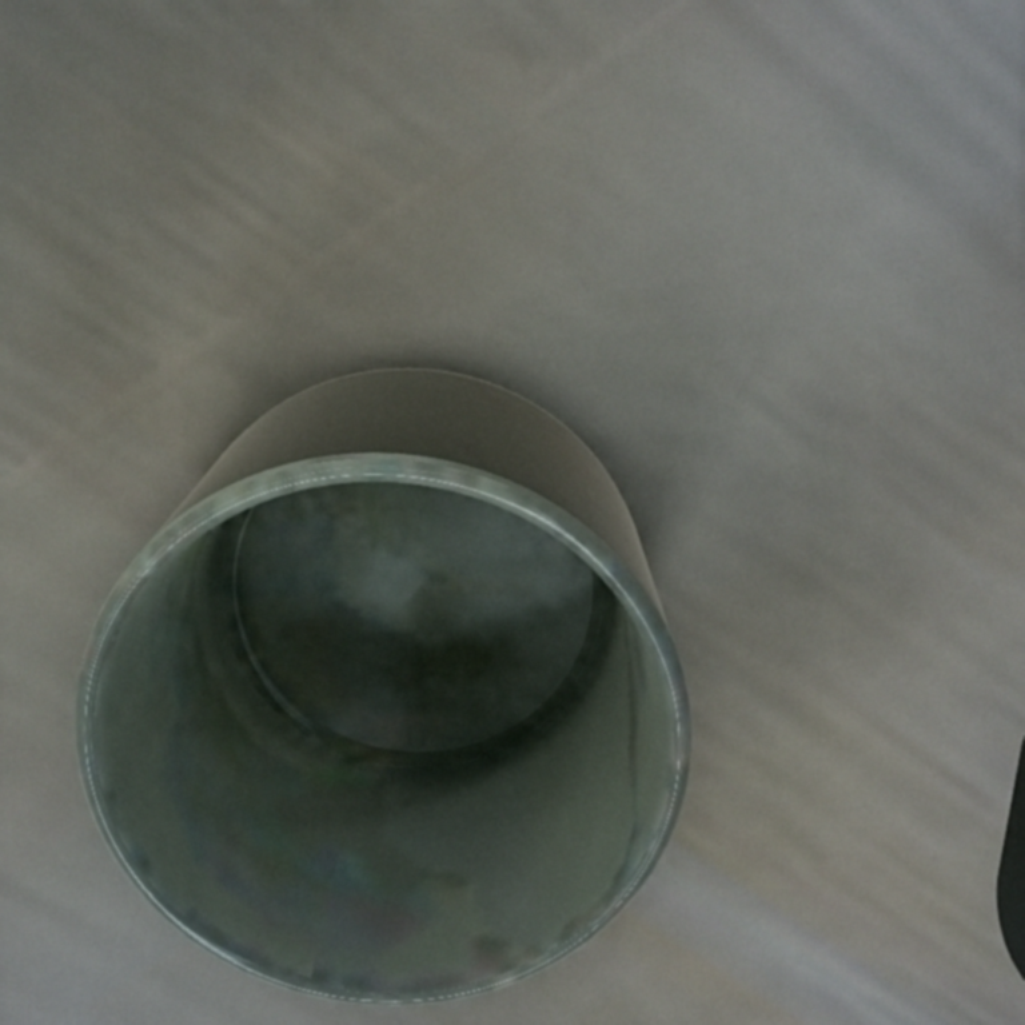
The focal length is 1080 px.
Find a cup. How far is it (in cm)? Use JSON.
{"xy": [390, 670], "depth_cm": 13.8}
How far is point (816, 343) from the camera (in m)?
0.132
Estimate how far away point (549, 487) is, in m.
0.096
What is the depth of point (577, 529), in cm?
9.2
